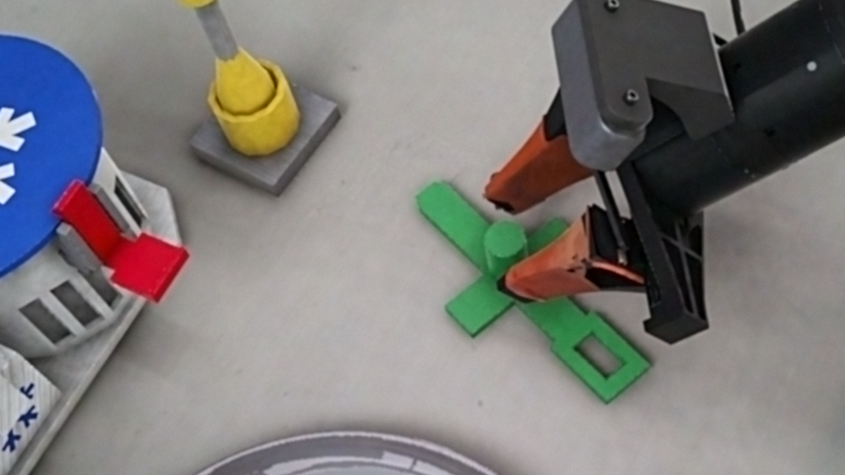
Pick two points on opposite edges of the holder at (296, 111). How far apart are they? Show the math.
True size ~ 6.2 cm
Edges: (229, 173), (288, 82)
Apparent size = sqrt((288 - 229)**2 + (173 - 82)**2) = 108 px
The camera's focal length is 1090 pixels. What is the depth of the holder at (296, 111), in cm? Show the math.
Depth = focal length * true size / apparent size = 1090 * 6.2 / 108 = 62.6 cm
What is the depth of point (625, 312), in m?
0.543
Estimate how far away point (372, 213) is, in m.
0.592
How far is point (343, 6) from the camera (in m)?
0.663
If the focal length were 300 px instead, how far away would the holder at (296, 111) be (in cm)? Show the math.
Depth = focal length * true size / apparent size = 300 * 6.2 / 108 = 17.2 cm
